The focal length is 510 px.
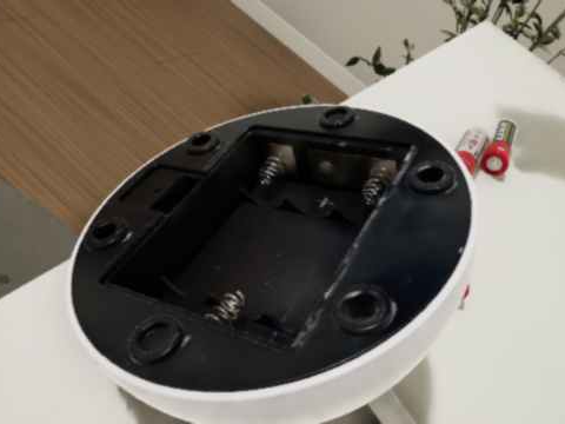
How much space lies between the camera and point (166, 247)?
119 mm

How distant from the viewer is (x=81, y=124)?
122.8 centimetres

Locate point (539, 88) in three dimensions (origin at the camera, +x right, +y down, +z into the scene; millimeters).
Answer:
(205, -98, 398)

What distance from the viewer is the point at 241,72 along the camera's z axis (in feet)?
5.475

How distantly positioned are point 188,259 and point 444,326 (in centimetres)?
6.4

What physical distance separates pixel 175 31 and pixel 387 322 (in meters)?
1.734

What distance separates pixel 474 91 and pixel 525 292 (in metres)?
0.172

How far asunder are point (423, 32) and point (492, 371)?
163.9cm

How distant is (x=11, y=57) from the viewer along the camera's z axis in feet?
4.194

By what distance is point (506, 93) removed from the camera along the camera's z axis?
0.359m

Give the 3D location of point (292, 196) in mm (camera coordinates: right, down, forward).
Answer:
(3, -4, 138)

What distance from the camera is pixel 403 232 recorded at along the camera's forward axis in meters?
0.094

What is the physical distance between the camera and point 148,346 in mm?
88

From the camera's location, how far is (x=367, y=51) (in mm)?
1764

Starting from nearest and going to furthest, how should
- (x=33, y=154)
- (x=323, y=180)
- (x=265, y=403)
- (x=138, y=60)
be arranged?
(x=265, y=403)
(x=323, y=180)
(x=33, y=154)
(x=138, y=60)

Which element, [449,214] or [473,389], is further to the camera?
[473,389]

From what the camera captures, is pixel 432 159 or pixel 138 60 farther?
pixel 138 60
